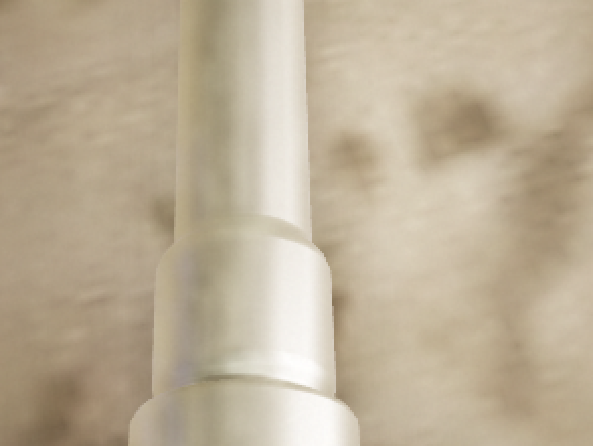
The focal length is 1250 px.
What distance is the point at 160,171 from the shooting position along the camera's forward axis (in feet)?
0.464

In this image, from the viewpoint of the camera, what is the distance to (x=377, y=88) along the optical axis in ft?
0.484

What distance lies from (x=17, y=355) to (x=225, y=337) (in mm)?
32

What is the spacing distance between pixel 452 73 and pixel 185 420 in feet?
0.207

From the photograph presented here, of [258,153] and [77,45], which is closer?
[258,153]

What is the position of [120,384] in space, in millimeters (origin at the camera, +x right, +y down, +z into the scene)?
(-18, 17, 128)

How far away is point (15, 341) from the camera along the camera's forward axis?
0.131 m

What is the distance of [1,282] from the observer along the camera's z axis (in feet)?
0.440

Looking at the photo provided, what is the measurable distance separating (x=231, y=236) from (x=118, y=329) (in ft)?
0.082

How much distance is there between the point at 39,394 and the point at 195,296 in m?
0.027

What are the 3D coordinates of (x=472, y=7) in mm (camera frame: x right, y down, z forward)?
(21, -26, 154)

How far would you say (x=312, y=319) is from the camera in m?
0.112

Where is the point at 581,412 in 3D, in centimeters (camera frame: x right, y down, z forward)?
(2.9, 1.9, 12.8)

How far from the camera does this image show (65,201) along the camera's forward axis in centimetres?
13.9

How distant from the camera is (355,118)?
14.5 centimetres

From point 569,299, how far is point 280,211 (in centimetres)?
3.6

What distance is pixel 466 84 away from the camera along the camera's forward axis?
5.82 inches

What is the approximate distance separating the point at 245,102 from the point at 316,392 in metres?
0.032

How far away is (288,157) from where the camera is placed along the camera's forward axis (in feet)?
0.399
